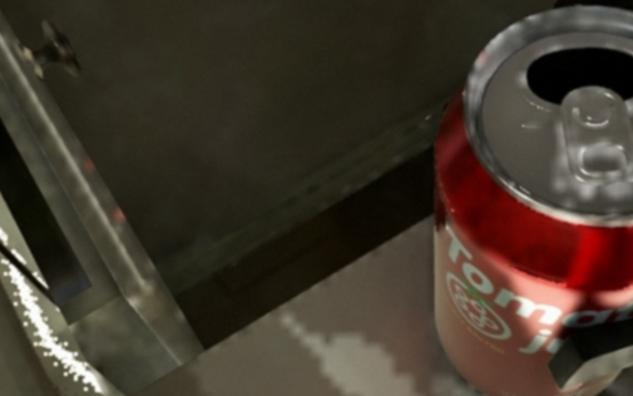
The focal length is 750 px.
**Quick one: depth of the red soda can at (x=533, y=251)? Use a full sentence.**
In this image, the depth of the red soda can at (x=533, y=251) is roughly 14.6 cm.

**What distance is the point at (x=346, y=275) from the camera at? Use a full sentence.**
The photo places the point at (x=346, y=275) at a depth of 26.5 cm.

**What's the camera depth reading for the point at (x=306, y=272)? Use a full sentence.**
Along the camera's viewing axis, the point at (x=306, y=272) is 117.1 cm out.

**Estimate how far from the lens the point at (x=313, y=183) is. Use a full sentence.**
The z-distance from the camera to the point at (x=313, y=183) is 118.8 cm.

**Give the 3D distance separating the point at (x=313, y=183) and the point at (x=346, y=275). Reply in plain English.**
Straight-line distance, the point at (x=313, y=183) to the point at (x=346, y=275): 92.4 cm.

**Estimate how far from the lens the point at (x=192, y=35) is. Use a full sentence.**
The camera is separated from the point at (x=192, y=35) by 82.0 cm.

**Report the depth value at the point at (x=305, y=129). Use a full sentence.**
Looking through the camera, the point at (x=305, y=129) is about 106.6 cm away.

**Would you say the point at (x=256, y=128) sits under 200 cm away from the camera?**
Yep

